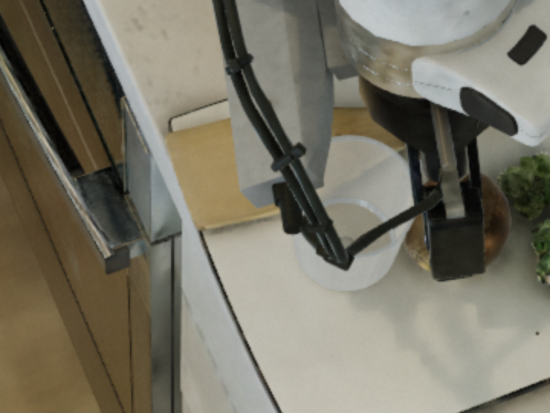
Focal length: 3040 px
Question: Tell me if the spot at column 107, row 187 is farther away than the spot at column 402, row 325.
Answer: Yes

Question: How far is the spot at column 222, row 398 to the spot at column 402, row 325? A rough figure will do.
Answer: Roughly 0.3 metres

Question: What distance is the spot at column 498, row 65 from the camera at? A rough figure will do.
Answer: Roughly 1.4 metres

